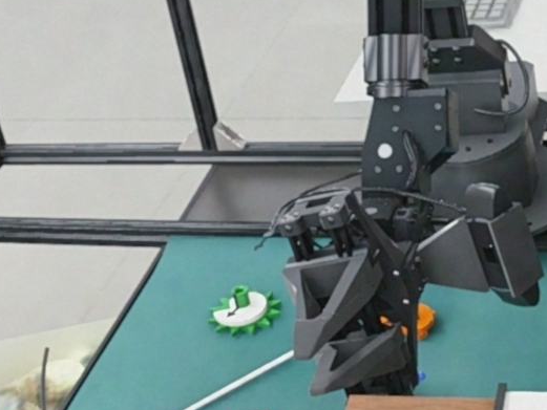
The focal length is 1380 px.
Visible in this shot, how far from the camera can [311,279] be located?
91.1 centimetres

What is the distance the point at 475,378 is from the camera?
3.875 feet

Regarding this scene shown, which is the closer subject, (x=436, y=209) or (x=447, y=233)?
(x=447, y=233)

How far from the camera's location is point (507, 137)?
1288 millimetres

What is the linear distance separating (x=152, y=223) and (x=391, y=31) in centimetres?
49.2

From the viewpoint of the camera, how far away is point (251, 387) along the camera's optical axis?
48.23 inches

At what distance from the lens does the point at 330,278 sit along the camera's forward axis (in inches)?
35.69

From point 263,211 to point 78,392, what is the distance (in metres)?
0.316

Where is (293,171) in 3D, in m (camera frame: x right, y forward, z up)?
(0.022, 1.536, 0.037)

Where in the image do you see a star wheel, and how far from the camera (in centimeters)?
[257, 305], 130.5 centimeters

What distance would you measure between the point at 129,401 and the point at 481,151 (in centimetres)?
39.3

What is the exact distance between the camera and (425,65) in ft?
3.414

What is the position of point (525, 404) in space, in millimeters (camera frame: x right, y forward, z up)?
(131, 726, -104)

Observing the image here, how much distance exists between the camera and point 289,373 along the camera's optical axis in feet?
4.041

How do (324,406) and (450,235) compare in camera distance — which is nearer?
(450,235)

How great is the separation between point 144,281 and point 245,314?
14.9cm

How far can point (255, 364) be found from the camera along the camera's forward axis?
49.29 inches

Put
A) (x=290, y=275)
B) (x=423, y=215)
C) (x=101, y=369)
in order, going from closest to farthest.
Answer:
(x=290, y=275)
(x=423, y=215)
(x=101, y=369)
